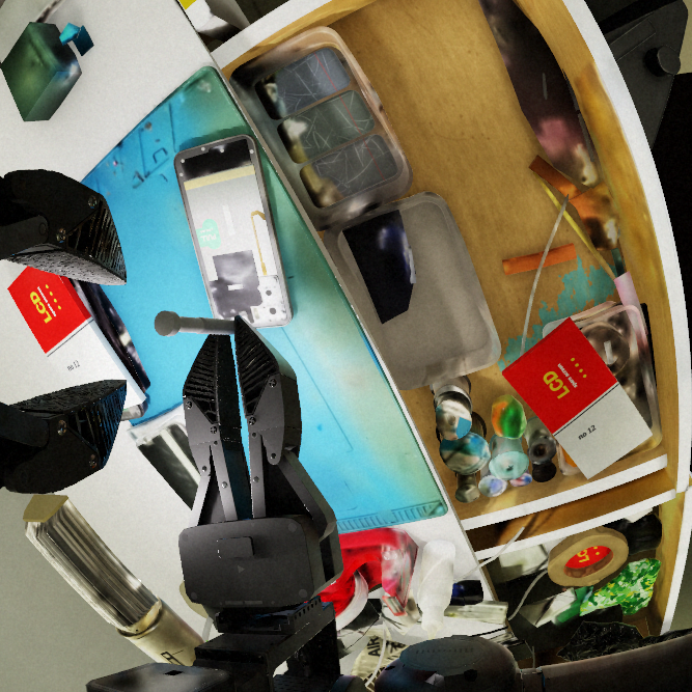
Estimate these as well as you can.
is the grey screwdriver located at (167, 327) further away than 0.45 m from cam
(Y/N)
N.
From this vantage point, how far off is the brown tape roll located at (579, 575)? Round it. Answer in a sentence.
From the lens, the brown tape roll located at (579, 575) is about 0.54 m away.
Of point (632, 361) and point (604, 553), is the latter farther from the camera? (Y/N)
Y.
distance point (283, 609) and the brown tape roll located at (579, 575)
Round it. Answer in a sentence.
The direct distance between point (283, 609) and the brown tape roll located at (579, 575) works out to 0.55 m.
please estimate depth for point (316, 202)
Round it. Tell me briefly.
The camera sees point (316, 202) at a depth of 0.38 m.
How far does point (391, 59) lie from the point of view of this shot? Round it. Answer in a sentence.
The estimated depth of point (391, 59) from the camera is 0.33 m.
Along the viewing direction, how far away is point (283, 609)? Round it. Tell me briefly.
The picture puts point (283, 609) at a depth of 0.20 m.
